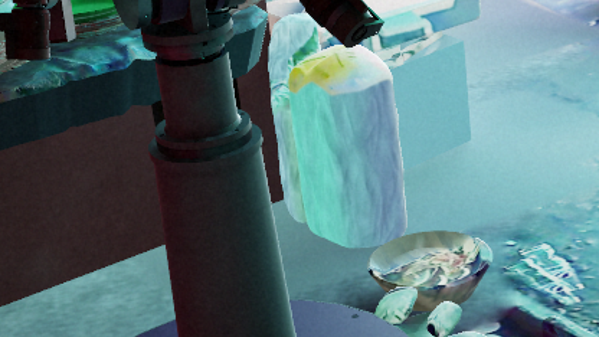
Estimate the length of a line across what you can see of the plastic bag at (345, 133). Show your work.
Real size ≈ 46.2 cm
Opposite edges: (336, 44), (358, 247)
Apparent size = sqrt((358 - 336)^2 + (247 - 44)^2) = 204 px
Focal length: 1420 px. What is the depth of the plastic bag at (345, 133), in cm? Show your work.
Depth = focal length * real size / apparent size = 1420 * 46.2 / 204 = 321.6 cm
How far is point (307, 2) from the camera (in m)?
2.230
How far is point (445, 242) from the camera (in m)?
3.114
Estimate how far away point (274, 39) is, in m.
3.349
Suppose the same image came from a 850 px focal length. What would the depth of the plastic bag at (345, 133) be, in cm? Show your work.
Depth = focal length * real size / apparent size = 850 * 46.2 / 204 = 192.5 cm
